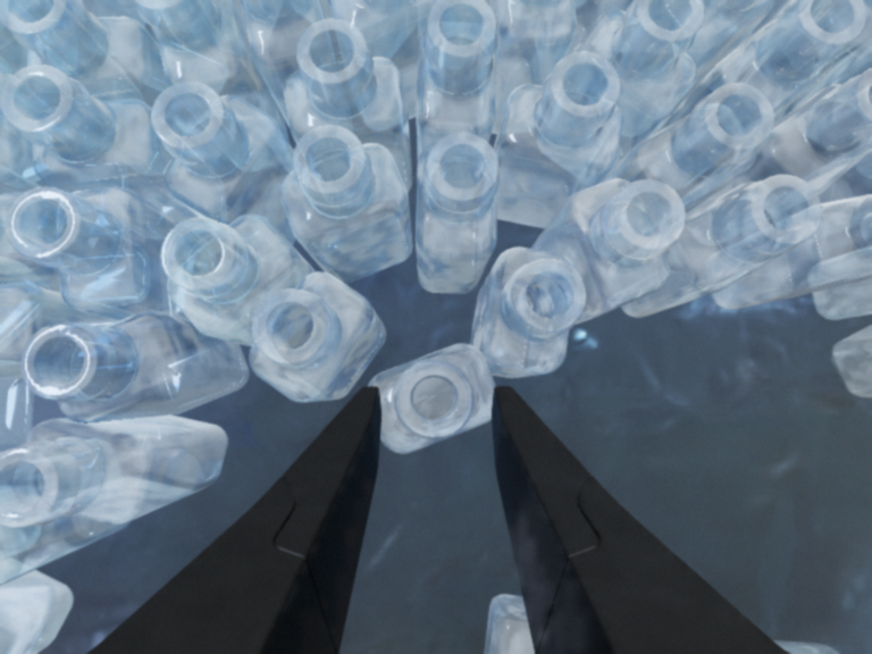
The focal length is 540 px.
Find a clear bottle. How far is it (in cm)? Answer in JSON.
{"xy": [296, 332], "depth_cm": 18.0}
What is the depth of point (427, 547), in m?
0.20
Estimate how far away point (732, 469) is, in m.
0.20
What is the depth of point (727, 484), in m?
0.20
